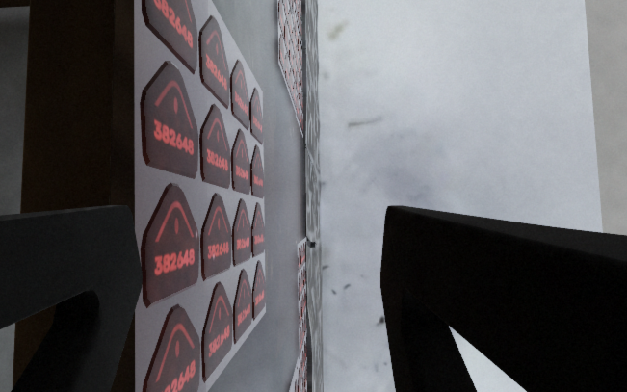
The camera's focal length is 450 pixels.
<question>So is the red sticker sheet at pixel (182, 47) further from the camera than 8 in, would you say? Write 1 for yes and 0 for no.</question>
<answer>0</answer>
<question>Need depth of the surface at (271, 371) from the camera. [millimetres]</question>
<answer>273</answer>
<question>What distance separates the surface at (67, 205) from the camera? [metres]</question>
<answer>0.196</answer>
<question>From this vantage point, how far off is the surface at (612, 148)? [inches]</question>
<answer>37.9</answer>
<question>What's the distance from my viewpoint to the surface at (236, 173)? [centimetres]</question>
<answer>17.6</answer>
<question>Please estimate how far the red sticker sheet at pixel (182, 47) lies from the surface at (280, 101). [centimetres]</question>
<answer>24.9</answer>
